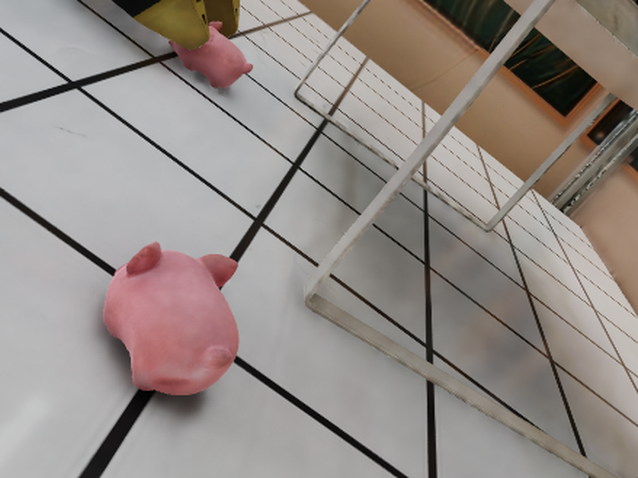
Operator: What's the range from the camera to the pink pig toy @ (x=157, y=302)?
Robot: Approx. 179 mm.
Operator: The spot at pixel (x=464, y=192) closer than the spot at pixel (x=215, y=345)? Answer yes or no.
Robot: No.
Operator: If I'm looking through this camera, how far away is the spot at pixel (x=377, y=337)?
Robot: Approx. 291 mm.
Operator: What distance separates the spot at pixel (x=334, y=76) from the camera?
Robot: Approx. 693 mm.
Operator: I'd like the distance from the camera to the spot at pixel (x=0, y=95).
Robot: Approx. 255 mm.
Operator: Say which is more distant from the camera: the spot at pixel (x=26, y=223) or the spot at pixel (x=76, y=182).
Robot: The spot at pixel (x=76, y=182).
